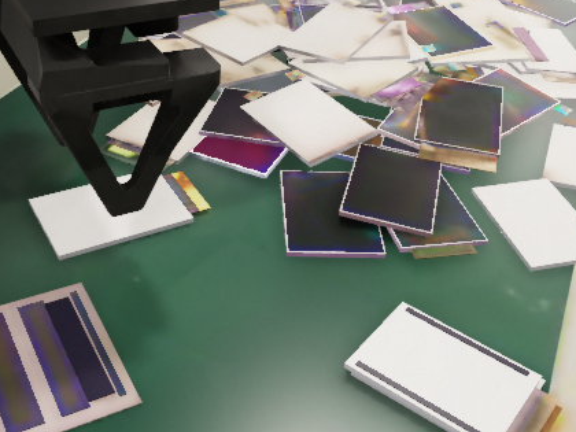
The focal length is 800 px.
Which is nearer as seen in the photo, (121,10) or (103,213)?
(121,10)

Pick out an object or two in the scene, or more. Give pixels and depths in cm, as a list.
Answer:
- white panel (469,381): 30.2 cm
- dark panel (458,233): 37.7 cm

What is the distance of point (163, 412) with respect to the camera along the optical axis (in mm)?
289

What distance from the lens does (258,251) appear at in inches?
14.26

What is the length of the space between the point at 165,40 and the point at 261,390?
25.0cm

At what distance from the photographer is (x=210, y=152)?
0.415 metres

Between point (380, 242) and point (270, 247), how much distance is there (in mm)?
51

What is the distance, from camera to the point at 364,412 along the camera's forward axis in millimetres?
295

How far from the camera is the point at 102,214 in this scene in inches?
14.56

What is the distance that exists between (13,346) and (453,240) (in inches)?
7.76

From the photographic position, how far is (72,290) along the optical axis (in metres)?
0.333

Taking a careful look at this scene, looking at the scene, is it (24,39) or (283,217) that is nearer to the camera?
(24,39)

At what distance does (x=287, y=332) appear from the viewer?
12.75 inches

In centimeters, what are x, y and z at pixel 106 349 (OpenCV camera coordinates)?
(-7.0, 5.1, 30.9)

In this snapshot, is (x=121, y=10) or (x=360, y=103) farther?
(x=360, y=103)

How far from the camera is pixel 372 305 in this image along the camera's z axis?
0.340 meters

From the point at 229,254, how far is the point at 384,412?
0.105 metres

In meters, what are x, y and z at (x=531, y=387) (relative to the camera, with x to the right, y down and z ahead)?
(0.093, 0.065, 0.302)
